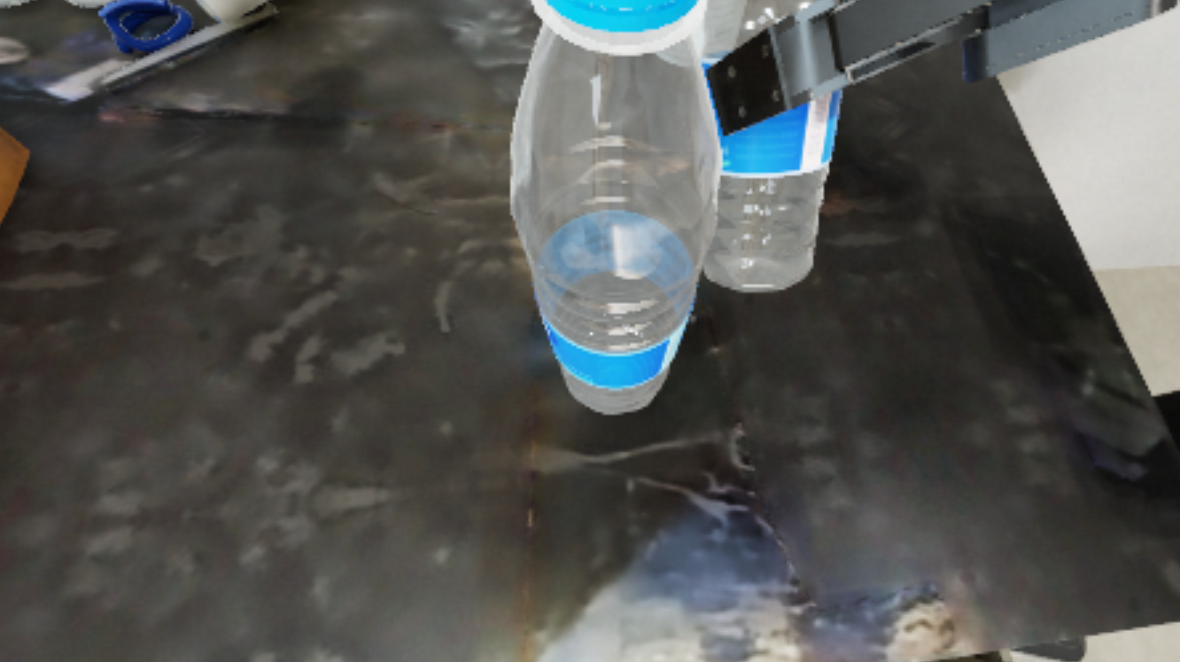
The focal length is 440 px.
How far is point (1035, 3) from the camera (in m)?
0.12
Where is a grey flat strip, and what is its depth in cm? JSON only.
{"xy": [131, 73], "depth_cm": 31.5}
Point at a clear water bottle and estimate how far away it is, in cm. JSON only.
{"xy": [641, 147], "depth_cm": 9.0}
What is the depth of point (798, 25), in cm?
14.4
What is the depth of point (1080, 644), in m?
0.81
